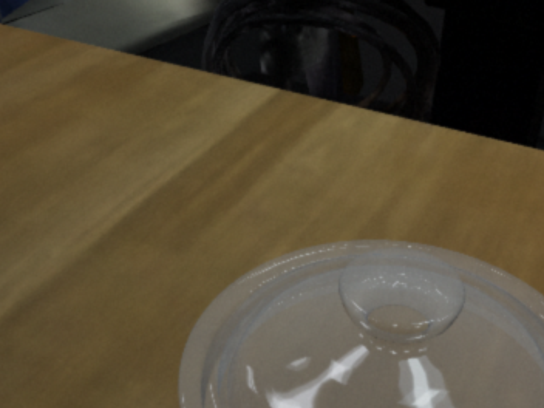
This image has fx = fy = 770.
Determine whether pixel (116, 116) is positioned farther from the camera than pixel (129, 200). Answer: yes
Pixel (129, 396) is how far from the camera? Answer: ~177 mm
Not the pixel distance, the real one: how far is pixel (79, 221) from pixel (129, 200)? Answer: ~17 mm
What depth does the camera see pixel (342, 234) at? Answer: ~229 mm
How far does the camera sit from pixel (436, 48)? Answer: ~490 mm
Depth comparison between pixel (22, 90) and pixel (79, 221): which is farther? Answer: pixel (22, 90)
